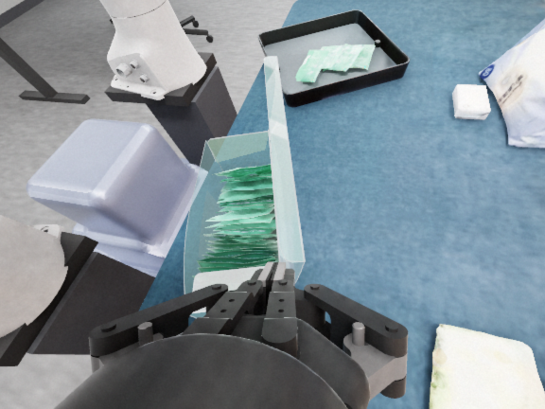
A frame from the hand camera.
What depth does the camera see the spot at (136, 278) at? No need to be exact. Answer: 52 centimetres.
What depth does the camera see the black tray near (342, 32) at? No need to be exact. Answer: 64 centimetres.
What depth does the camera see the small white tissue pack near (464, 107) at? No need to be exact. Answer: 41 centimetres.
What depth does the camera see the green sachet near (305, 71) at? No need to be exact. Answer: 57 centimetres.
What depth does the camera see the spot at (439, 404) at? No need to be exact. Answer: 23 centimetres.
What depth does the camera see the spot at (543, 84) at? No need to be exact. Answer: 34 centimetres.
